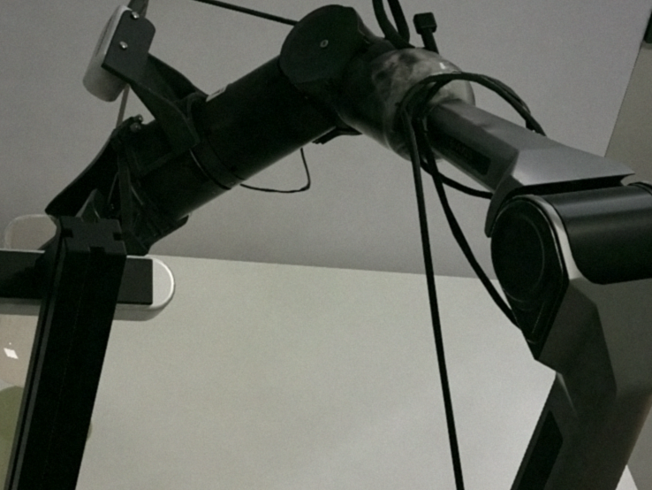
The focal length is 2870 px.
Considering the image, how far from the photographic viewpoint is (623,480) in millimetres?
2192

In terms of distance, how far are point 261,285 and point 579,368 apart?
764 mm

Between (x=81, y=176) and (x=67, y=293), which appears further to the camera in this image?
(x=81, y=176)

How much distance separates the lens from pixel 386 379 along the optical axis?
2.233 m

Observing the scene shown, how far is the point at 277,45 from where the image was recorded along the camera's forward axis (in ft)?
7.259

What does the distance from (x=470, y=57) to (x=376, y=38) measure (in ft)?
1.708

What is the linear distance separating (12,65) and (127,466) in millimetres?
328

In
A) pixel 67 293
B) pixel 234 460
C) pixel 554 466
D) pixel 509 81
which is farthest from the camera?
pixel 509 81

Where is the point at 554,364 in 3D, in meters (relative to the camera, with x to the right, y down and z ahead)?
(0.124, 0.065, 1.565)

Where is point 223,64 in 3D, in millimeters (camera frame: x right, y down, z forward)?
(-79, -139, 2213)

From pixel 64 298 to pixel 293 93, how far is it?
1.320ft

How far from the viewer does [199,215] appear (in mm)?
2292

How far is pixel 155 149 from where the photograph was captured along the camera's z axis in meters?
1.784

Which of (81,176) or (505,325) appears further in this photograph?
(505,325)

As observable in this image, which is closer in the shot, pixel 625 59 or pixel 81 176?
pixel 81 176

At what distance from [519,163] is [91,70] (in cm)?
32.2

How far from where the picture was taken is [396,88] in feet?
5.519

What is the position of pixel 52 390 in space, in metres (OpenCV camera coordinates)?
(-0.135, 0.072, 1.413)

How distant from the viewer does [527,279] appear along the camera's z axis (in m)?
1.557

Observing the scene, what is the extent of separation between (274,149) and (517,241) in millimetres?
256

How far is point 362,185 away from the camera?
2305 mm

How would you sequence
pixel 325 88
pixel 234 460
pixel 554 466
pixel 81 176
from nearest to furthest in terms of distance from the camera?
pixel 554 466 < pixel 325 88 < pixel 81 176 < pixel 234 460

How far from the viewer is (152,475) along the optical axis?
207.1 centimetres
